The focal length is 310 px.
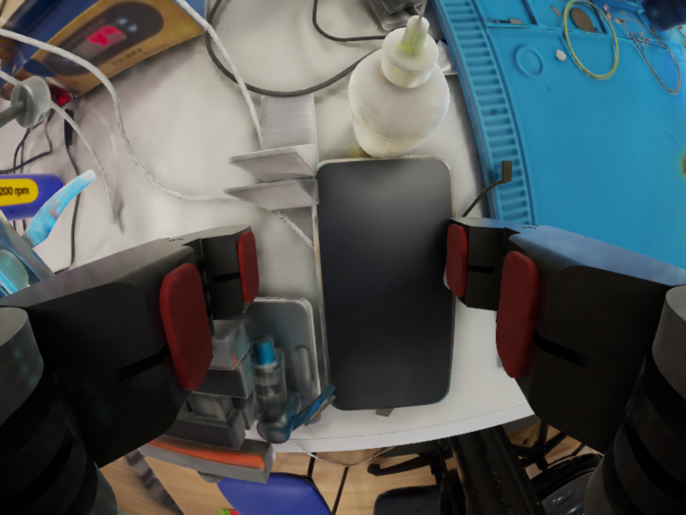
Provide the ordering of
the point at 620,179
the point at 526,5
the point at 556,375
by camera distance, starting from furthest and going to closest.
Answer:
the point at 620,179 → the point at 526,5 → the point at 556,375

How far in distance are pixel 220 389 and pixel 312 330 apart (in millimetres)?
71

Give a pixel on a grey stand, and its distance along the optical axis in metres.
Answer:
(286, 167), 0.144 metres

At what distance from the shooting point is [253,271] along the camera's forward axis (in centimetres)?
15.2

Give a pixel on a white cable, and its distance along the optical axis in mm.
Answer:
[225,55], 129 mm

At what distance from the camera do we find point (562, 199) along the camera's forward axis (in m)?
0.163

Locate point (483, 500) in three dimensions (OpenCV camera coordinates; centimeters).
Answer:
(29.8, 51.3, 45.4)

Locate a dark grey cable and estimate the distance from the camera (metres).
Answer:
[259,91], 0.160 metres

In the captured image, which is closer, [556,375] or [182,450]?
[556,375]

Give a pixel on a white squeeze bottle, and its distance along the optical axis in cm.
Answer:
[384, 126], 10.6 cm

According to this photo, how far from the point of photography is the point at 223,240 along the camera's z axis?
127mm

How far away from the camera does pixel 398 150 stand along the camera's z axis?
0.454 ft

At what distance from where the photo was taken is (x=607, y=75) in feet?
0.444

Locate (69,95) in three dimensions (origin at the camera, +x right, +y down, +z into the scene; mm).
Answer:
(-227, -135, 155)

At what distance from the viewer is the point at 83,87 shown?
15.8 centimetres

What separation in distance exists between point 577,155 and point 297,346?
0.755 ft

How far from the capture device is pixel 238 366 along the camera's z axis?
0.144 meters

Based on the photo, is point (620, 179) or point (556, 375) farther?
point (620, 179)

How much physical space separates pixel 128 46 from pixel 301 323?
22.9 centimetres

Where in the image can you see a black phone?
(363,199)

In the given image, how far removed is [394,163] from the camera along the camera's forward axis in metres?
0.167

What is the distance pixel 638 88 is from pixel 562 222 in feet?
0.490
